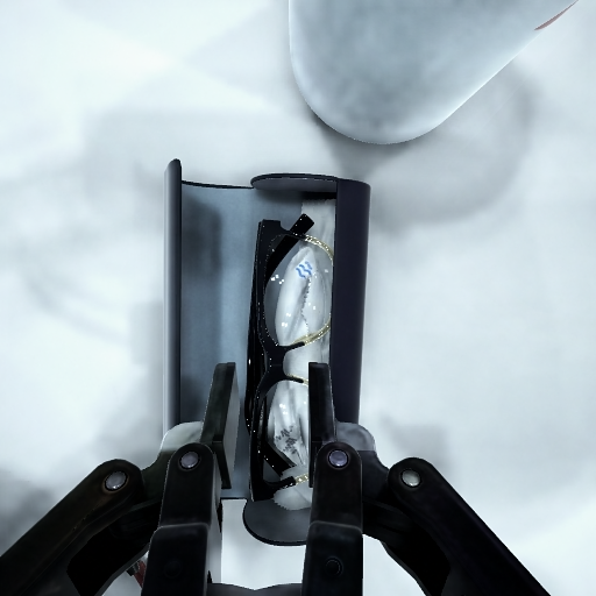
### Is the point at (540,47) located at the right of the gripper, in this picture? Return a boolean.
true

### By how much should the gripper move forward to bring its tips level with the glasses near (278,290)? (Unit: cm)
4.4

### Where's the point at (406,378) relative to the claw, left or right?
right

### How far is the point at (540,47) in front of your fingers, counting only the gripper's forward direction? (Unit: cm)
11.6

### Is the tool tip left of the point at (185,411)? Return a boolean.
false

### Give me the range from the camera to the point at (185,411). (Unit: cm)
20.7

### Before approaching the glasses near (278,290), how far must I move horizontally and vertically to be lined up? (Unit: cm)
0.0 right, 1.4 up

